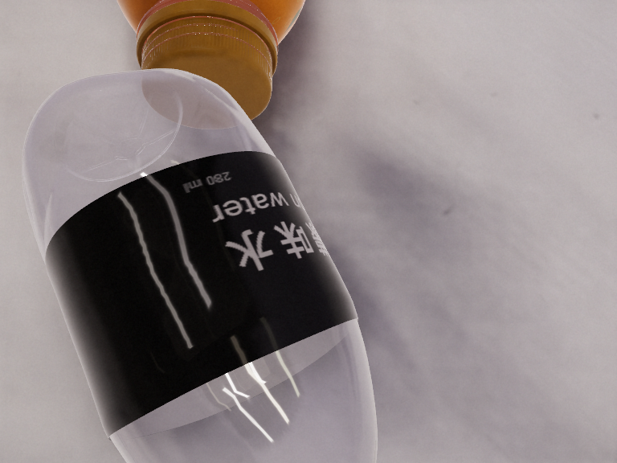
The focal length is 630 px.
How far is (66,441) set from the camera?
167mm

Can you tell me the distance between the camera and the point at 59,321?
0.594 ft

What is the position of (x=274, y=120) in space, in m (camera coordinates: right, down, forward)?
(-0.012, -0.038, 0.215)

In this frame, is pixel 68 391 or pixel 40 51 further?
pixel 40 51

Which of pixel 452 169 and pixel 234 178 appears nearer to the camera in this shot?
pixel 234 178

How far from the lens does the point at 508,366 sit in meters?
0.18

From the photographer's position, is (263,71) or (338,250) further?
(338,250)

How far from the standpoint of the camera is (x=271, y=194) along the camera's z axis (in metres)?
0.13

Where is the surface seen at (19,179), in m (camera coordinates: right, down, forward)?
(-0.092, -0.017, 0.201)

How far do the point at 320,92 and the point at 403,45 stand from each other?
0.04 meters

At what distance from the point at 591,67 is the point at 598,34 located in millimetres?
17

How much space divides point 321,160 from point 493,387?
8.9 cm

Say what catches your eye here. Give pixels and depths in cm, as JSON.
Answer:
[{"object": "small clear plastic bottle", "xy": [206, 316], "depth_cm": 11.6}]

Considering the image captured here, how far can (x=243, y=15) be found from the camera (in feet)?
0.56

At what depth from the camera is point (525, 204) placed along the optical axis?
205 millimetres

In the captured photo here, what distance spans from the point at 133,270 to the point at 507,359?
11.4cm

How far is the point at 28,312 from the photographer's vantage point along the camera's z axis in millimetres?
182

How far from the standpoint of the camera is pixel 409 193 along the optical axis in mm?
205
